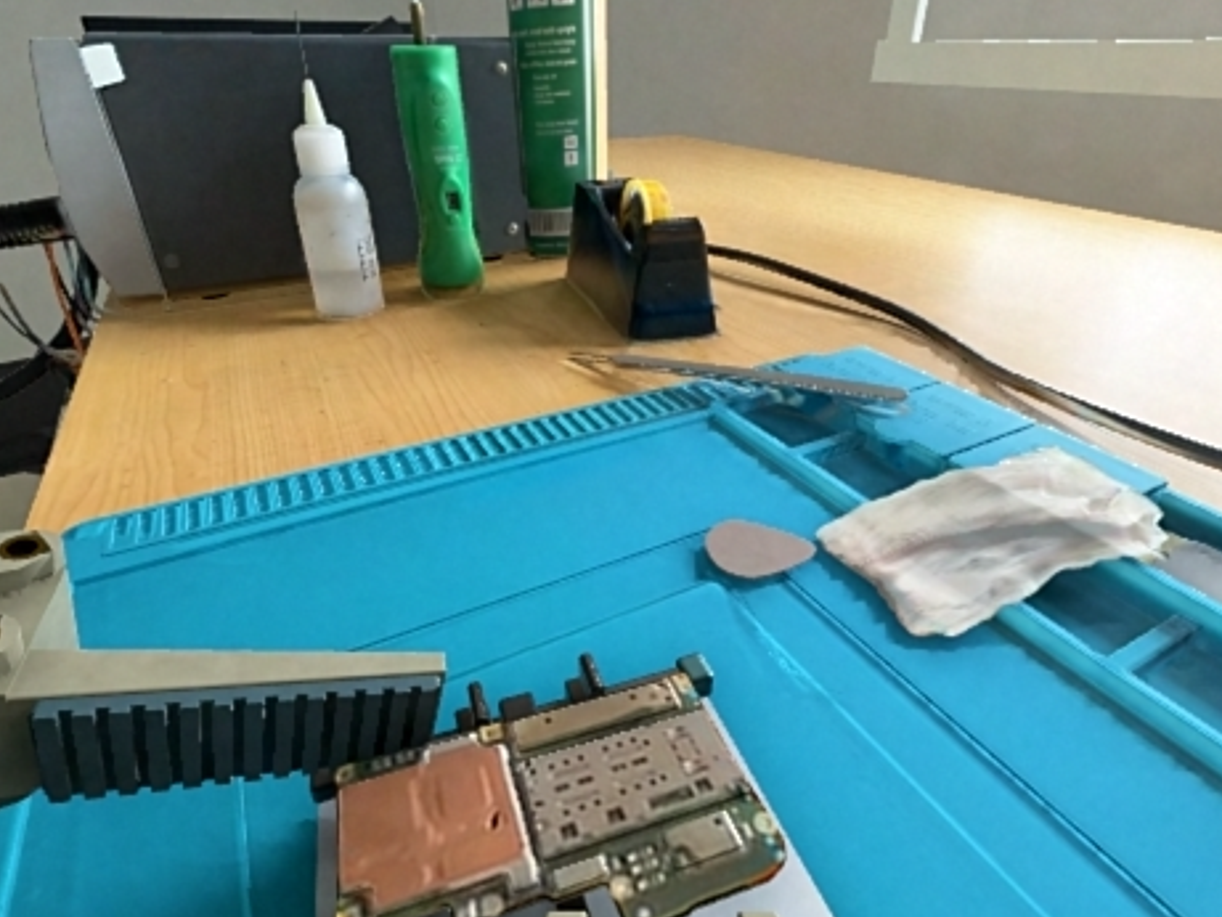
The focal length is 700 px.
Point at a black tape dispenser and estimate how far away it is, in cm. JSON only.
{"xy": [677, 279], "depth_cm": 34.7}
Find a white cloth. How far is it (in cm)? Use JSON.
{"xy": [929, 576], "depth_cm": 18.7}
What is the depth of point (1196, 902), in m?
0.121
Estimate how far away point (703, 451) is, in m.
0.256
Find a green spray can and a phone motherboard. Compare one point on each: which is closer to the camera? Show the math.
Green spray can: at (565, 27), depth ≈ 42.5 cm
Phone motherboard: at (491, 809), depth ≈ 10.9 cm
Comparison: 10.9 < 42.5
Answer: phone motherboard
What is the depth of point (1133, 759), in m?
0.145
